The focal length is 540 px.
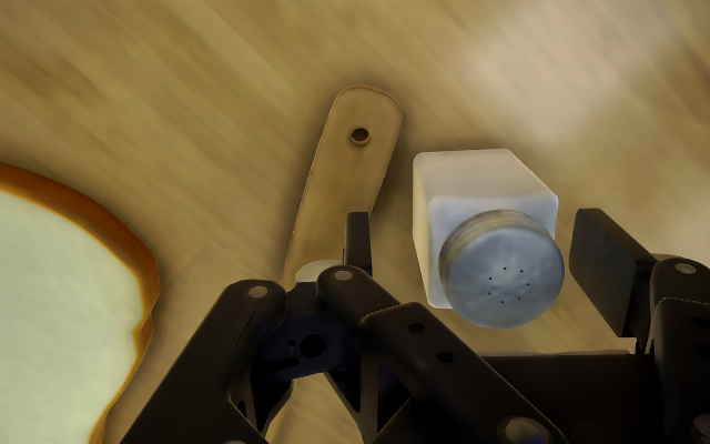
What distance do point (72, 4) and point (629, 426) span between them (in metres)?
0.188

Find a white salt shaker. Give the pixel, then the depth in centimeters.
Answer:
(443,177), 16.1 centimeters

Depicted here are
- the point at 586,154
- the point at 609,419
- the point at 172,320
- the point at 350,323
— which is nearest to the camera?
the point at 609,419

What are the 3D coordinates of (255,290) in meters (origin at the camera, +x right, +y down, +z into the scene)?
(-0.021, 0.014, 0.114)

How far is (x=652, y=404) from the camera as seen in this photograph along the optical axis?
84 millimetres

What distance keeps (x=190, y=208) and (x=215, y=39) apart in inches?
2.44

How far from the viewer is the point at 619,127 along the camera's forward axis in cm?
18.9

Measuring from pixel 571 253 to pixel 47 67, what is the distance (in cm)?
18.1

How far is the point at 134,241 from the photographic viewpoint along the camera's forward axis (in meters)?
0.199

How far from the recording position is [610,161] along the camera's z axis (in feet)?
0.637

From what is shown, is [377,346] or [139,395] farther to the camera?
[139,395]

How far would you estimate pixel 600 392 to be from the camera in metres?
0.087

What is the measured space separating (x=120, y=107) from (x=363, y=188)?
0.289 ft

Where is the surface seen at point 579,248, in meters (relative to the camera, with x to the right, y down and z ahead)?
(0.067, 0.008, 0.160)

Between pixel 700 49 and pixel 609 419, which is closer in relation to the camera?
pixel 609 419

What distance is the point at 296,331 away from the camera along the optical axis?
0.376 ft

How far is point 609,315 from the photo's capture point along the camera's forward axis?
0.464ft

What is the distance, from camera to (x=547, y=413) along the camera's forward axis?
3.27 inches
